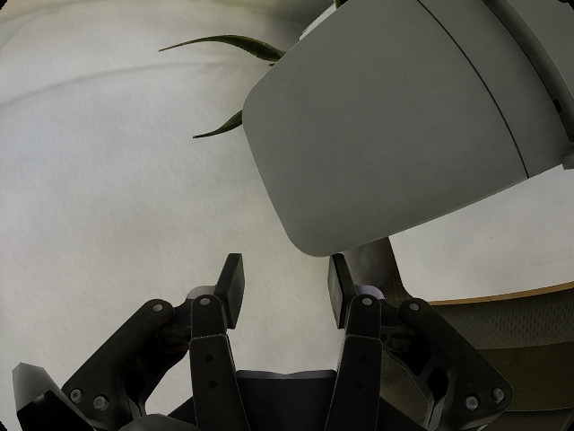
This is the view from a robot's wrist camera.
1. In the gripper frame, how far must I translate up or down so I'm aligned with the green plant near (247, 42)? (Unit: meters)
Up 0.133 m.
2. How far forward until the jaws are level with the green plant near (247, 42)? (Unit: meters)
Around 0.046 m.
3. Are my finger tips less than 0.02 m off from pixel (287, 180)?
No.
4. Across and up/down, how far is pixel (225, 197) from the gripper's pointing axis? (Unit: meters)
Left 0.122 m, down 0.064 m.
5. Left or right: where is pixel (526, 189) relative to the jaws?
Right.
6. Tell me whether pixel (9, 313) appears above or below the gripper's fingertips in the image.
Below.
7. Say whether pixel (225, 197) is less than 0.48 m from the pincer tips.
Yes.
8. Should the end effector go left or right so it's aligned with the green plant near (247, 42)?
Left.
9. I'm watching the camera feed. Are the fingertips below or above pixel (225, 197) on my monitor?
Below.
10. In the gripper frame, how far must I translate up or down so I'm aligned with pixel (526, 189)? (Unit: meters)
Up 0.028 m.
